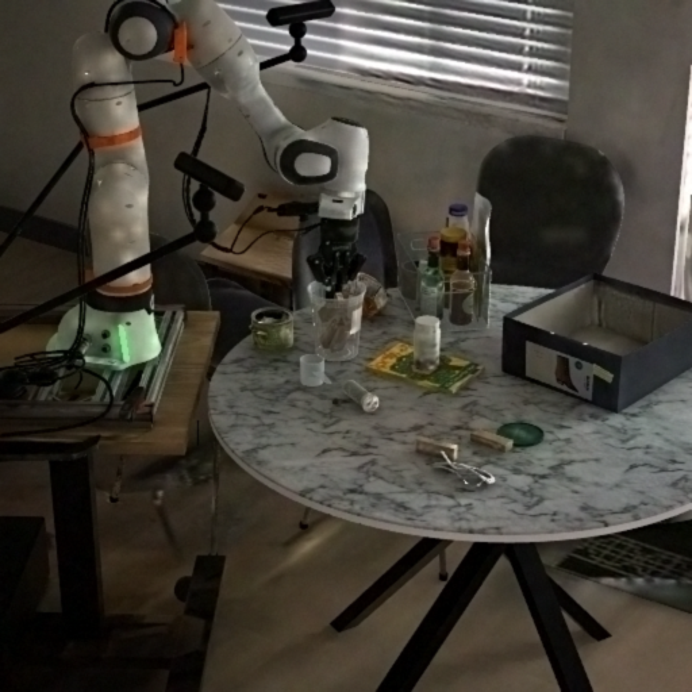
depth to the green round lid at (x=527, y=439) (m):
2.92
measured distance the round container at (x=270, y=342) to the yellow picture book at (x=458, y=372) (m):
0.39
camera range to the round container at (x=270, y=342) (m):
3.26
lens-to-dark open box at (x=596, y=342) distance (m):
3.31
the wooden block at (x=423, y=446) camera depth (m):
2.87
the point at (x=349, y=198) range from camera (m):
3.10
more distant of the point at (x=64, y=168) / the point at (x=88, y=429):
point at (x=64, y=168)
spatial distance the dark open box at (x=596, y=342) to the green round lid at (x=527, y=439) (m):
0.46
